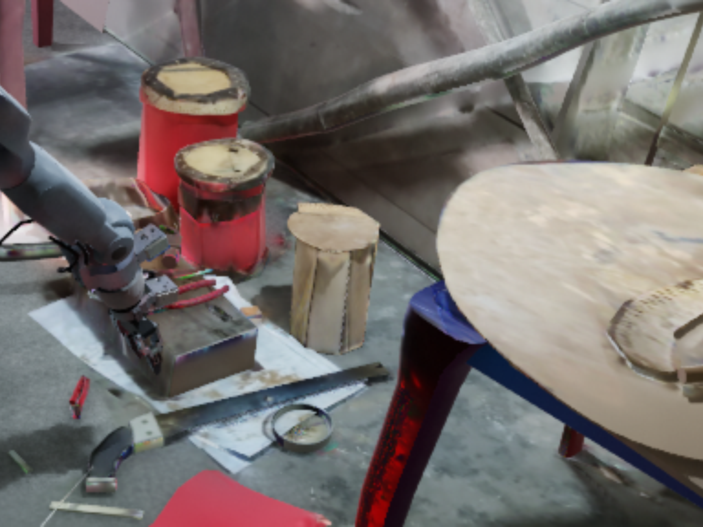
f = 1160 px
**Which one is closer to the lens, the large round tan disc @ 502,231 or the small red drum @ 211,198, in this image?
A: the large round tan disc
B: the small red drum**
A: the large round tan disc

**In terms of depth, which comes first from the camera: the hand saw @ 151,429 or the curved tan strip @ 681,306?
A: the curved tan strip
B: the hand saw**
A: the curved tan strip

**Checking: how far is the surface at 75,387 from my camera right now?
A: 2.0 m
B: 3.7 m**
A: 2.0 m

**Hey, which is nearer the camera, the surface at 361,215 or the surface at 127,251?
A: the surface at 127,251
B: the surface at 361,215**
A: the surface at 127,251

**The tan wooden drum @ 330,282 — depth?
A: 1.4 m
B: 2.1 m**
B: 2.1 m

**How much depth separates the surface at 30,193 from the surface at 176,74?
A: 1.0 m
B: 0.6 m
C: 0.4 m
D: 0.2 m**
A: 1.0 m

**Q: distance between the curved tan strip @ 681,306 and the hand saw @ 151,429?
A: 1.6 m
B: 0.5 m
C: 0.9 m
D: 2.9 m**
C: 0.9 m

**What is the distance between the camera and the surface at 207,75?
A: 4.7 m
B: 2.5 m
C: 1.3 m
D: 0.7 m**
B: 2.5 m

